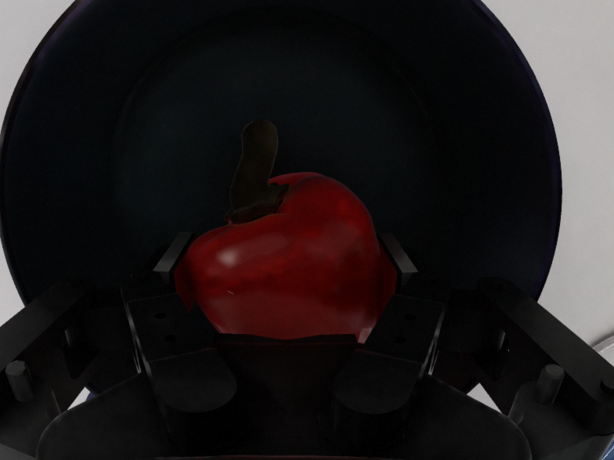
<question>Is the spot at [384, 292] or the spot at [544, 19] the nearer one?</question>
<answer>the spot at [384, 292]</answer>
<question>How far are the spot at [583, 283] and the spot at [294, 229] from each other (m)?</question>
<answer>~0.209 meters</answer>
<question>Identify the one closer to the camera: the spot at [294, 229] or the spot at [530, 55].</question>
<answer>the spot at [294, 229]</answer>
<question>Please determine how far apart the spot at [530, 55] and the spot at [544, 19] are. Give it in m.</question>
<answer>~0.022 meters</answer>
<question>How much distance separates the camera from the spot at [565, 4] (m)?</question>
<answer>~0.166 meters</answer>
